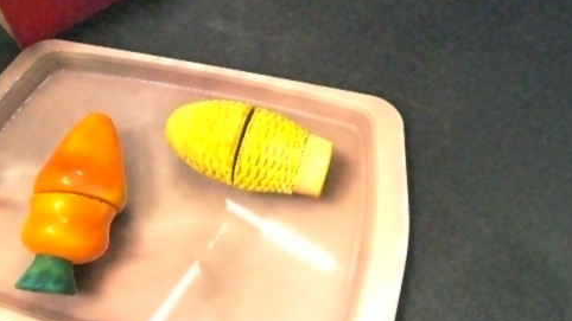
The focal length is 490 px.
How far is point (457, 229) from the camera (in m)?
0.22
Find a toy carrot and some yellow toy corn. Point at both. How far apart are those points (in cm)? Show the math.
Toy carrot: at (43, 232), depth ≈ 18.8 cm
Yellow toy corn: at (285, 167), depth ≈ 20.9 cm
Difference across the image ≈ 9.6 cm
Depth difference = 20.9 − 18.8 = 2.1 cm
Distance = √(difference across the image² + depth difference²) = √(9.6² + 2.1²) = 9.8 cm
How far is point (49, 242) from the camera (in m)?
0.19
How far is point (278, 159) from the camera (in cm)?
20.9
